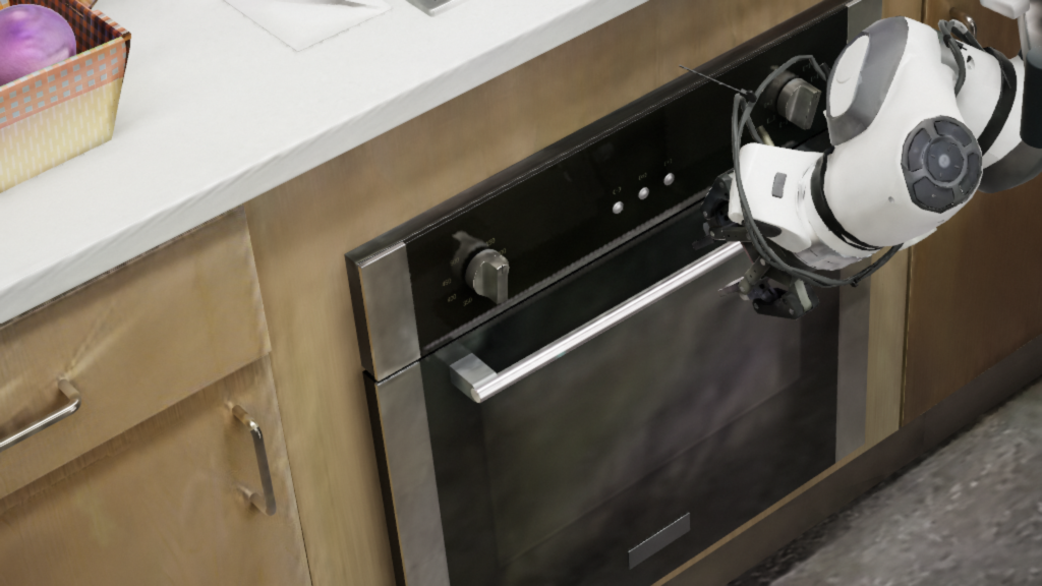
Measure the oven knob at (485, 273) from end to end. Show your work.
Real size ≈ 4.1 cm
Endpoints: (485, 296), (487, 248)
Apparent size = √((487 − 485)² + (296 − 248)²) = 48 px
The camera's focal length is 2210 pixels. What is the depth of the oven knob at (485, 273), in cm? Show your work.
Distance = focal length × real size ÷ apparent size = 2210 × 4.1 ÷ 48 = 188.8 cm
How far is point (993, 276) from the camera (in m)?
2.458
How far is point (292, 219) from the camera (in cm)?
173.6
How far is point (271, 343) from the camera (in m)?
1.787
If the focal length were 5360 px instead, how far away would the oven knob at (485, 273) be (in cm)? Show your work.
Distance = focal length × real size ÷ apparent size = 5360 × 4.1 ÷ 48 = 457.8 cm
